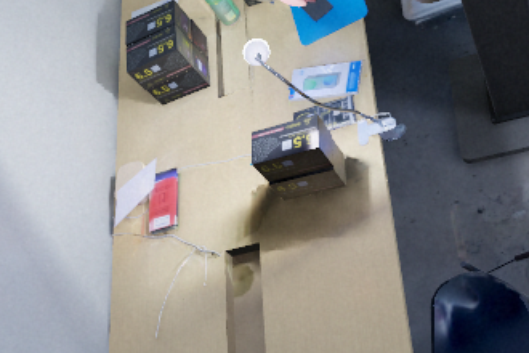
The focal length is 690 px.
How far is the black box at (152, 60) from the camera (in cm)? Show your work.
Physical size: about 20.9 cm
Opposite edges: (126, 73), (190, 43)
Size in pixels = sqrt((190 - 126)^2 + (73 - 43)^2) = 71 px
Depth = focal length * physical size / size in pixels = 690 * 20.9 / 71 = 203.1 cm
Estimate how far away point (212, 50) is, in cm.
215.3
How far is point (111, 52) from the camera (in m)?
2.338
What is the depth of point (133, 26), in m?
2.076
